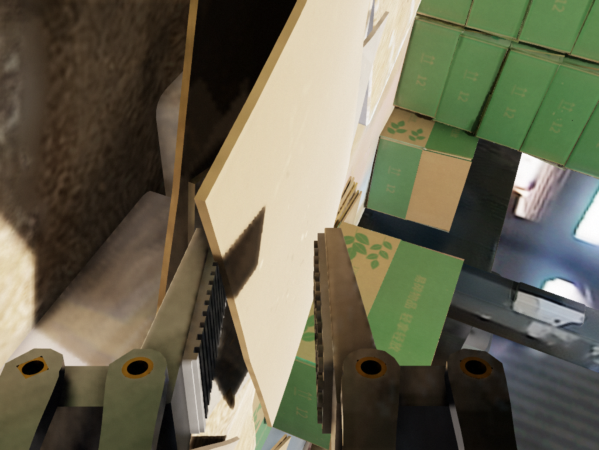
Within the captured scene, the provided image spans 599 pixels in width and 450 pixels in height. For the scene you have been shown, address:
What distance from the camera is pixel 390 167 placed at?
1.260 meters

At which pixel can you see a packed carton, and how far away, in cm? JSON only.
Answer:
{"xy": [530, 68], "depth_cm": 109.6}

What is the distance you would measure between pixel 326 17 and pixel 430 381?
0.120m

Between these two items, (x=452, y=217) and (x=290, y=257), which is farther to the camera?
(x=452, y=217)

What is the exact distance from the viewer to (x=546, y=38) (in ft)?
3.385

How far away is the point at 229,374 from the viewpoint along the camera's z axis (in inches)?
12.61

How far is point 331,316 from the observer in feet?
0.463

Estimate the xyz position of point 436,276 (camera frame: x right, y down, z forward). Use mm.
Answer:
(188, 71, 853)

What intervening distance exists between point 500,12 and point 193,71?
38.29 inches

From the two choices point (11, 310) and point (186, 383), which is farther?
point (11, 310)

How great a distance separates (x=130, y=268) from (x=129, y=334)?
1.48 inches

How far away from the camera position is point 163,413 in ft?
0.375

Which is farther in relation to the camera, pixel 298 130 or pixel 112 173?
pixel 112 173

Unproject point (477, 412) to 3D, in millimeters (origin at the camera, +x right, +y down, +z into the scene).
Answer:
(31, 33, 110)

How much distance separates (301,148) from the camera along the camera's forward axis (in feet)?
0.698

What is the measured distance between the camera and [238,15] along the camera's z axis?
0.205 metres

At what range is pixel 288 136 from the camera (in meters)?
0.188

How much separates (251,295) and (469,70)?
1044mm
